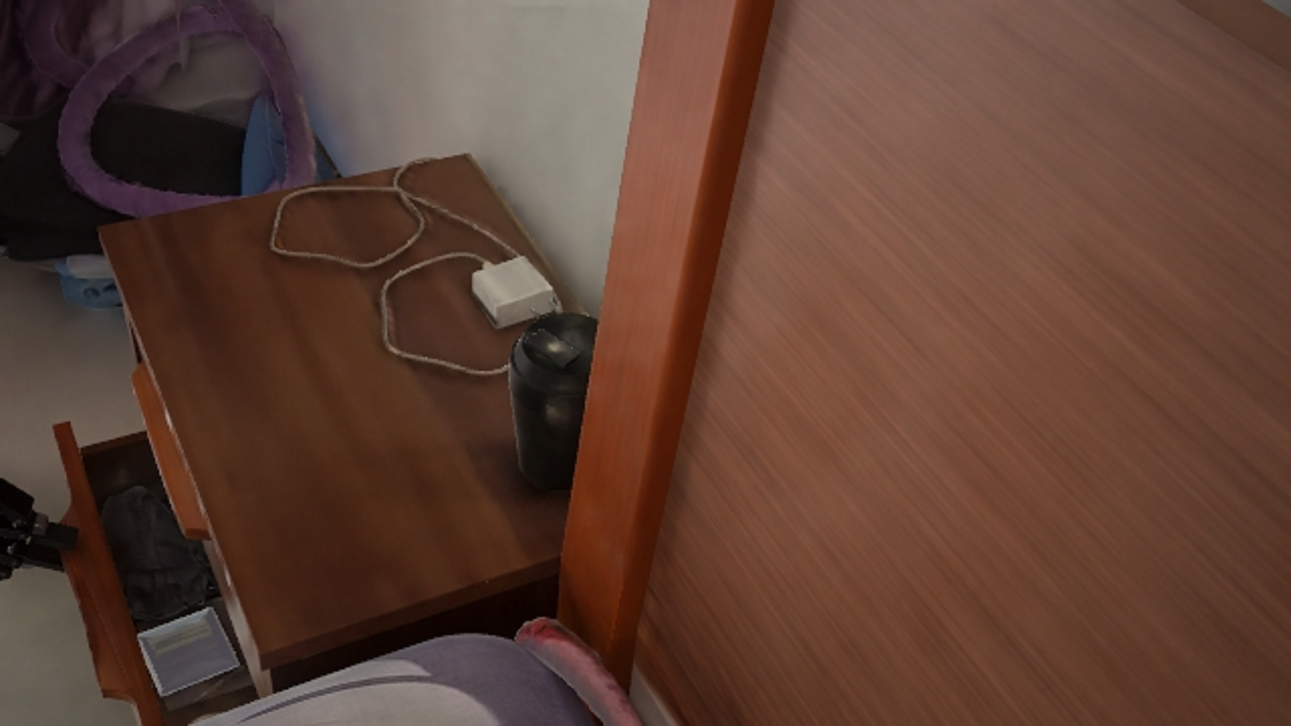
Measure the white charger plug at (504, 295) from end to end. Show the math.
Real span ≈ 6.6 cm
Opposite edges: (478, 304), (546, 281)
Apparent span = √((546 - 478)² + (304 - 281)²) = 72 px
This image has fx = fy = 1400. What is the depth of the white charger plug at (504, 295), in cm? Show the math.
Depth = focal length × real span / apparent span = 1400 × 6.6 / 72 = 128.3 cm
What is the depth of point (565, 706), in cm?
95.6
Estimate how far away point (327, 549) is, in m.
1.052
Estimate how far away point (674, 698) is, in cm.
97.8
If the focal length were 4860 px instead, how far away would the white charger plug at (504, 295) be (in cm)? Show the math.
Depth = focal length × real span / apparent span = 4860 × 6.6 / 72 = 445.5 cm
